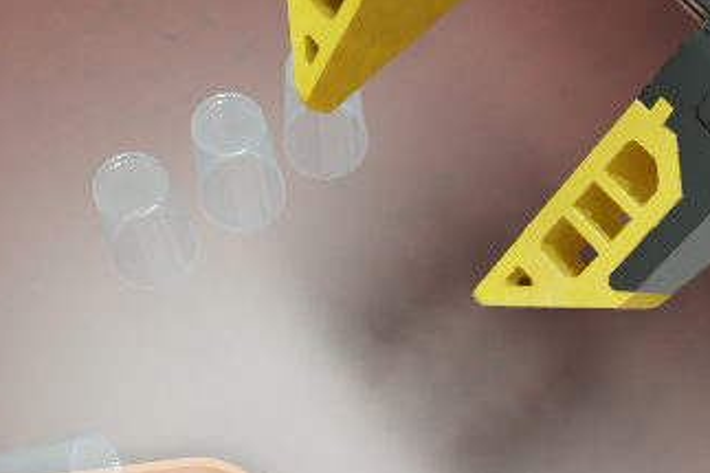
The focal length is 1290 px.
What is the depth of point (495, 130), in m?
0.48
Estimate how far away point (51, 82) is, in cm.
48.4
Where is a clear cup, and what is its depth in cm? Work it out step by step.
Position in the image: (220, 124)
Edge pixels: (195, 166), (276, 158)
Size in the image = sqrt((276 - 195)**2 + (166 - 158)**2) = 81 px
Real size ~ 2.7 cm
Depth = focal length * real size / size in the image = 1290 * 2.7 / 81 = 43.0 cm
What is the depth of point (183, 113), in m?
0.48
